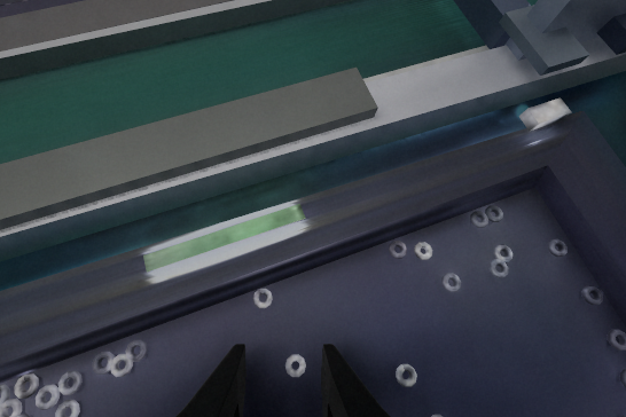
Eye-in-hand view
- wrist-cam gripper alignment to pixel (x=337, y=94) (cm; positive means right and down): 2.0, -7.4
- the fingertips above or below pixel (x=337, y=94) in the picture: below
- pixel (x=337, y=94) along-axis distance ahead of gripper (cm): 4.9
